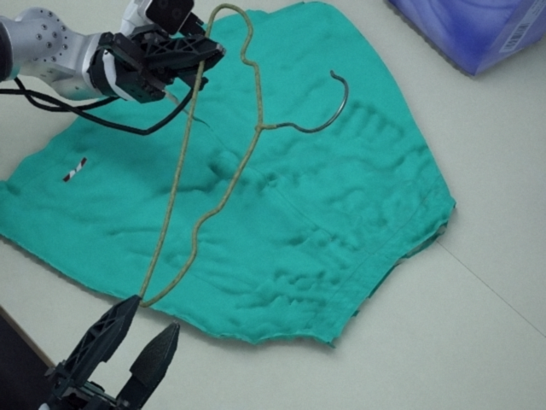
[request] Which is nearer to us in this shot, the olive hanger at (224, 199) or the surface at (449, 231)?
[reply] olive hanger at (224, 199)
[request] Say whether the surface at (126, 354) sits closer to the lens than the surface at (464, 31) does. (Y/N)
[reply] Y
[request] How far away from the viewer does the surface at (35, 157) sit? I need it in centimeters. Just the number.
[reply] 119.4
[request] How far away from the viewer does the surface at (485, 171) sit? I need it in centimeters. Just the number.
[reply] 130.4
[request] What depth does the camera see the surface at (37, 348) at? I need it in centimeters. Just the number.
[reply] 108.3
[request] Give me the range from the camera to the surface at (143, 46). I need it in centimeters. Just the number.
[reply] 107.1
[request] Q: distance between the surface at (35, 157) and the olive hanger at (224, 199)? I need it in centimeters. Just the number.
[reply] 33.9
